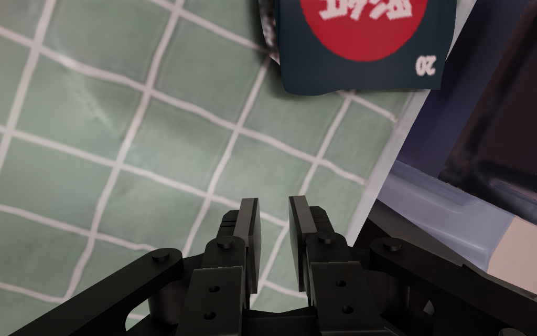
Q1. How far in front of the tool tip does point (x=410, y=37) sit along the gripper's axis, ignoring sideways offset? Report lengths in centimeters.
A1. Looks like 6.4 centimeters.

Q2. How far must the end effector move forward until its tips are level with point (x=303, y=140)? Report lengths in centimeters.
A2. Roughly 5.9 centimeters.

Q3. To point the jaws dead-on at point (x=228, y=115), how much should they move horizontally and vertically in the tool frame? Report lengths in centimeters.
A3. It's 2.3 centimeters left and 3.7 centimeters up.

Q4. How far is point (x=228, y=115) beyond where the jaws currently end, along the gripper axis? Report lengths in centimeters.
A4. 5.0 centimeters along the approach axis.

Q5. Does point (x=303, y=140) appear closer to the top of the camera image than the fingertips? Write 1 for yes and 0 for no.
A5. 1.

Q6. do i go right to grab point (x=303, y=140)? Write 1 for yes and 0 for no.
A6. 1

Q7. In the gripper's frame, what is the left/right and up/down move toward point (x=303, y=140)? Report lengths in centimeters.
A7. Move 1.7 centimeters right and 2.2 centimeters up.

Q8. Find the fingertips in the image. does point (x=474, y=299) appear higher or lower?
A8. Point (x=474, y=299) is lower in the image.

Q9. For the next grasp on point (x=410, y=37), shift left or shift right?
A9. I'd say right.

